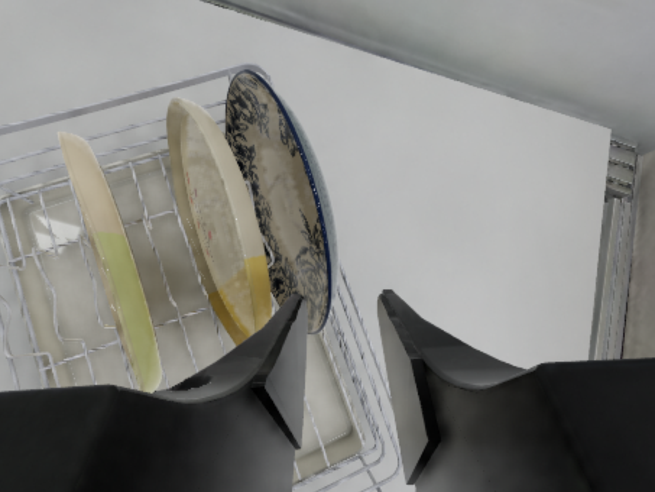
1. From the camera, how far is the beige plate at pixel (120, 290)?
Maybe 0.212 m.
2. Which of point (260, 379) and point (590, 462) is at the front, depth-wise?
Point (590, 462) is nearer.
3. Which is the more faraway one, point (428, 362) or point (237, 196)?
Point (237, 196) is farther.
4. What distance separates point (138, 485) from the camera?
About 0.036 m.
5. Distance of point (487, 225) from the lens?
Somewhere near 0.497 m.
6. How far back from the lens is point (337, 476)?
0.433 m, roughly.
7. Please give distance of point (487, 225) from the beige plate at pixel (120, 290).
Around 0.445 m, point to point.
